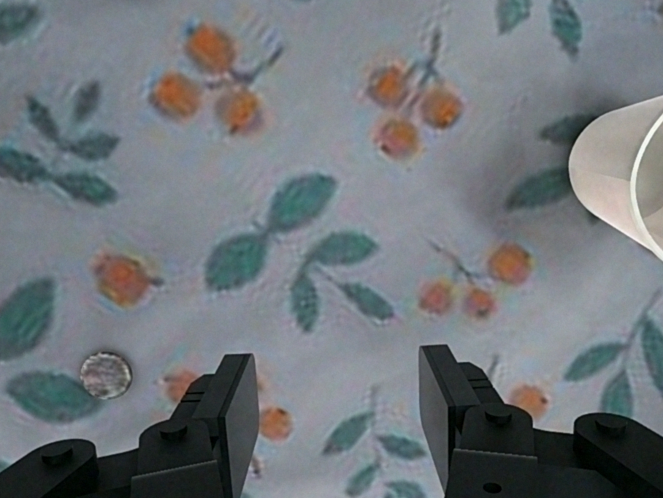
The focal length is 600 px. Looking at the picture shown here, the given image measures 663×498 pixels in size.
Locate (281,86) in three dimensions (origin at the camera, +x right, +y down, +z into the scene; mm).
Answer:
(-23, -74, 277)

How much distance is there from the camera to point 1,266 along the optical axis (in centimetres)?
29.0

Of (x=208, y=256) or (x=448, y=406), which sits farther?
(x=208, y=256)

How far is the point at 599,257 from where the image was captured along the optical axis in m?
0.297

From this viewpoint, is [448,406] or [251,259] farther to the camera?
[251,259]

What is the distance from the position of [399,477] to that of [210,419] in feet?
0.756

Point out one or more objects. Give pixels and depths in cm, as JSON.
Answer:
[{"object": "coin", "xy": [106, 382], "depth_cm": 30.1}]

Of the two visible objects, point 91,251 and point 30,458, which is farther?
point 91,251

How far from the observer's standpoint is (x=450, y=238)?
0.961ft

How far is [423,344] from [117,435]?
0.540 feet

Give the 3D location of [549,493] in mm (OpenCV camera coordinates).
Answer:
(38, 42, 101)

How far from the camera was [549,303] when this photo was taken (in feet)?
0.988

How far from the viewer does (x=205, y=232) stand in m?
0.289

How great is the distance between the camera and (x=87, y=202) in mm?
285

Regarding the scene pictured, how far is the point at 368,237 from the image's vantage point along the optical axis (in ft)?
0.958

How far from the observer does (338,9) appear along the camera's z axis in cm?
27.1

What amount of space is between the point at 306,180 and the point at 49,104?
0.119 meters

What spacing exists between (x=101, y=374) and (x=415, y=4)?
23.1 cm
